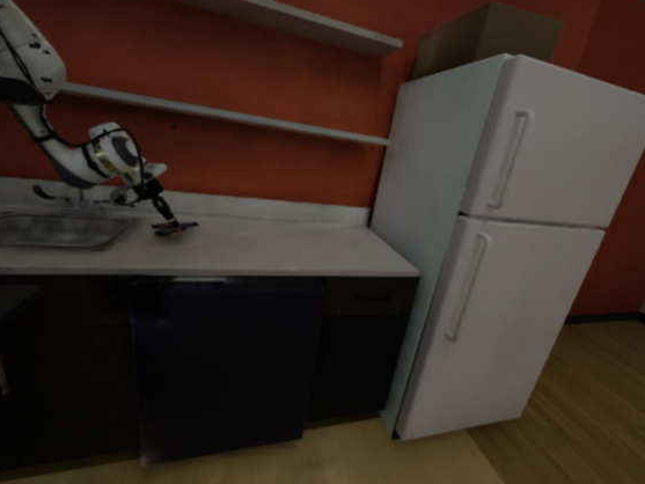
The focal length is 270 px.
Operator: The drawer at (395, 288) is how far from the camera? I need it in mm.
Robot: 1121
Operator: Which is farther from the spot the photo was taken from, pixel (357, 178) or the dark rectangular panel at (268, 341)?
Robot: pixel (357, 178)
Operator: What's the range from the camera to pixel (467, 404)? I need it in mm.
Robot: 1296
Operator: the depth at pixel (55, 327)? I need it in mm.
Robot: 862
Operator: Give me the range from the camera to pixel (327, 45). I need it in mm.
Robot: 1258
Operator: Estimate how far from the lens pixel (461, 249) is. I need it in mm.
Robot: 946
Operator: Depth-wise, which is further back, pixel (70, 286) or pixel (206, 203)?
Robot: pixel (206, 203)
